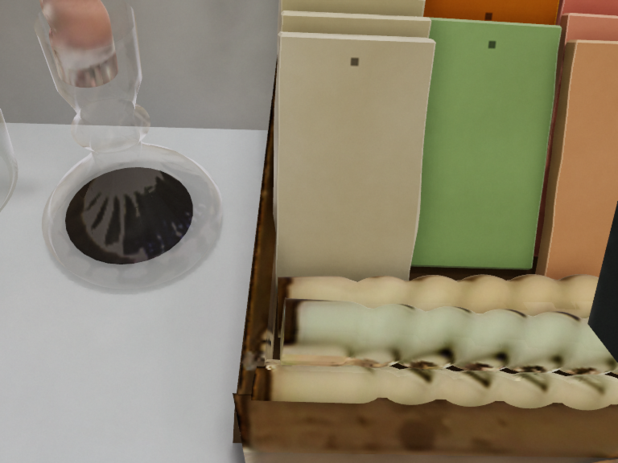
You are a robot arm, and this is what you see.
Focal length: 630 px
Question: What is the distance between the camera and the point at (418, 129) (m)? No need to be exact. Format: JSON
Answer: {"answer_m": 0.21}

Question: Along the viewing direction, how far away is the green twisted candle at (304, 321) (m)? No need to be exact. Format: JSON
Answer: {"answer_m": 0.19}

Question: what is the distance from camera to the glass candle holder at (170, 226) minus the distance to the cream slab at (360, 181)
(Unit: m) No need to be exact. Format: JSON
Answer: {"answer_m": 0.05}

Question: What depth does the camera see the point at (397, 120) at (m)? No need to be exact. Format: JSON
Answer: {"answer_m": 0.21}

Question: Camera-to-point at (607, 12) range (m)? No need to be exact. Format: JSON
Answer: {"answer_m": 0.23}

Question: Distance, the glass candle holder at (170, 226) to the cream slab at (360, 181) (m)? No need to be exact. Format: JSON
Answer: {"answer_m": 0.09}

Question: How far from the camera would you say the point at (319, 19) is (m)? No need to be exact. Format: JSON
Answer: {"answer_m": 0.20}

